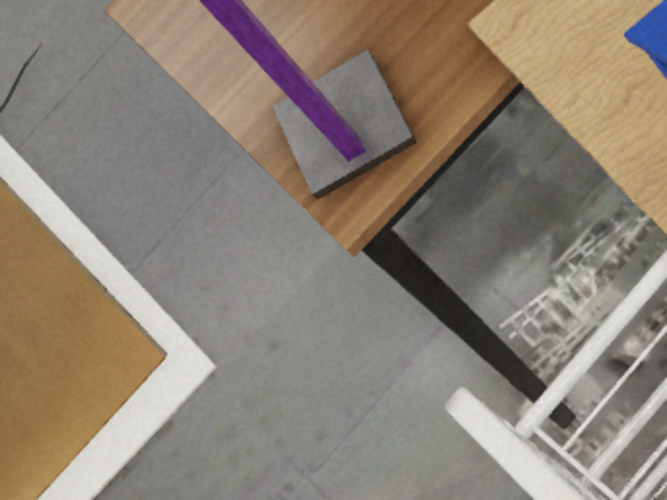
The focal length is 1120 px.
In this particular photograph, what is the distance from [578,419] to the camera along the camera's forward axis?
164.8 centimetres

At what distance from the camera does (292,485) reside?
178.6 cm

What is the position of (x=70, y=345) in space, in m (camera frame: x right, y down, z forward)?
(-0.461, 0.168, 2.011)

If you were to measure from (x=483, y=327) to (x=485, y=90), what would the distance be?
37.7cm

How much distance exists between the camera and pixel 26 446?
197.7cm

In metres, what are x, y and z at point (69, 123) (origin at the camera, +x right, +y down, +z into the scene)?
(-0.508, -0.243, 2.202)

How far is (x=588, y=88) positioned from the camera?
0.797 metres

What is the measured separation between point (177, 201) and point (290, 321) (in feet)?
1.107

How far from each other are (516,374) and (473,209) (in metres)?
0.530

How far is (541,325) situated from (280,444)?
46.1 cm

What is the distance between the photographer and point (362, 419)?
1.777 meters

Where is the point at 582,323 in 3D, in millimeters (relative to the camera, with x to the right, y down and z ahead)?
(379, 113, 1692)

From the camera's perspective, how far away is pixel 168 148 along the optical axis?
2093 millimetres

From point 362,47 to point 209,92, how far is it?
13.9cm

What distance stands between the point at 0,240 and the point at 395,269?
1373mm

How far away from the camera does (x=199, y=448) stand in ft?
6.134

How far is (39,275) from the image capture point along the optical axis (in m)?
2.086

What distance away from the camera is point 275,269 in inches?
75.81

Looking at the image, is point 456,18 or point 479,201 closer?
point 456,18
